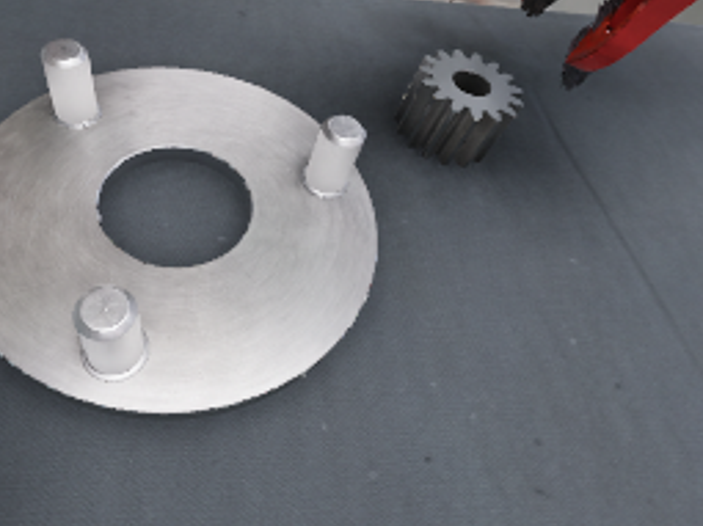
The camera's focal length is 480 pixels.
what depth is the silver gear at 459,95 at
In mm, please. 194
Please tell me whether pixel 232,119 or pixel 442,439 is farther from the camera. pixel 232,119
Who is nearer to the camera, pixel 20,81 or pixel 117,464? pixel 117,464
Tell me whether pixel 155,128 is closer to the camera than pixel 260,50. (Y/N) Y
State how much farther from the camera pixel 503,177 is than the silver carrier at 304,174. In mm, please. 44
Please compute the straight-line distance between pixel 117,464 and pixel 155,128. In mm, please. 113
